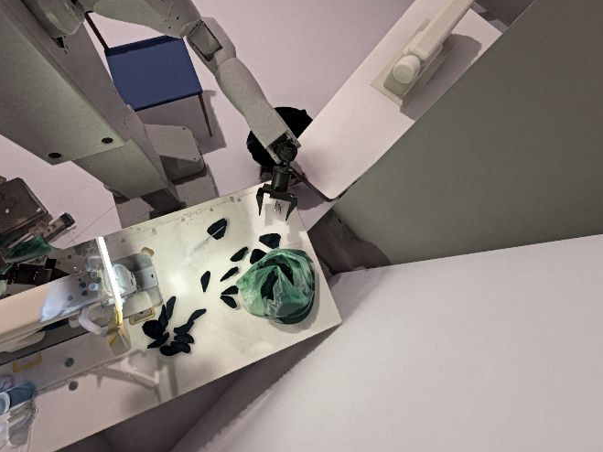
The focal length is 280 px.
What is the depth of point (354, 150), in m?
1.074
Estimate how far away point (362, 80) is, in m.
1.160
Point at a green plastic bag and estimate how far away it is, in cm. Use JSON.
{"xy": [275, 274], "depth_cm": 86.1}
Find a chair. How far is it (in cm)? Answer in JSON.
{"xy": [172, 80], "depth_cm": 140.4}
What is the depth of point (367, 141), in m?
1.089
